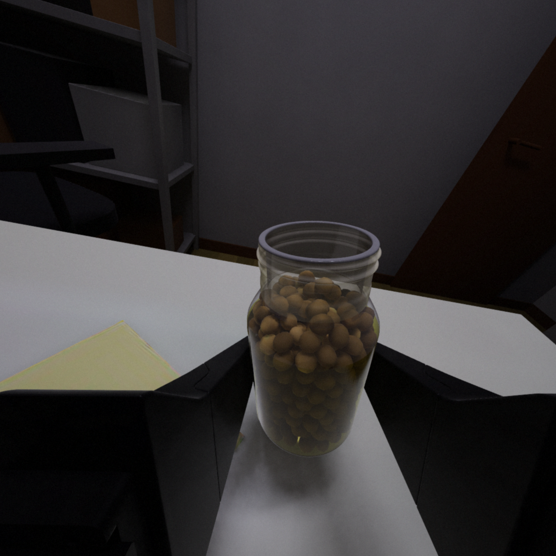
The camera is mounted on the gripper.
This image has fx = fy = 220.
- What's the depth to the surface at (99, 127)? I need it in cm.
- 83.6 cm
- How far would I have to move to get from the surface at (99, 127) to the clear jar at pixel (329, 308) in a straight line? I need it in cm.
- 115.9 cm
- How distant is the surface at (325, 494) from the surface at (333, 156)? I need it in cm.
- 136.1 cm
- Is the surface at (333, 156) more than 64 cm from where the picture was taken?
- Yep
- closer one? the clear jar at pixel (329, 308) / the surface at (540, 8)
- The clear jar at pixel (329, 308)
- Please report how much more distance separates the camera from the surface at (483, 197) than from the surface at (325, 494). I need it in cm.
- 117.1 cm
- Say the depth of the surface at (180, 143). I need it in cm.
- 109.7 cm
- From the camera, how far is the surface at (88, 266)? I need it in cm.
- 20.2 cm
